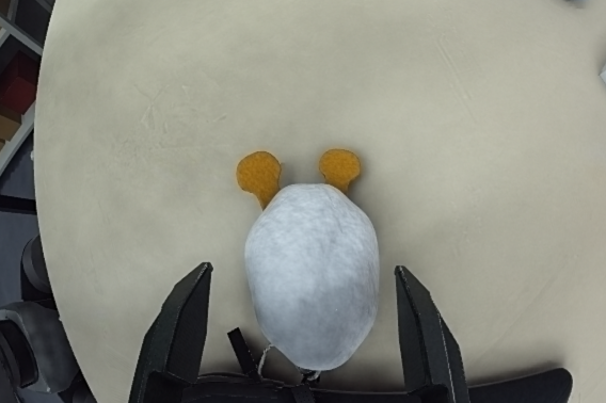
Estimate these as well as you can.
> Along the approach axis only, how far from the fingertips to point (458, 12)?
173 millimetres forward.
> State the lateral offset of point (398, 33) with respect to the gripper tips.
From here, 64 millimetres to the right.
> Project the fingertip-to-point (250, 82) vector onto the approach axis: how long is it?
Point (250, 82): 120 millimetres.
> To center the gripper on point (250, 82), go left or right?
Should be left.
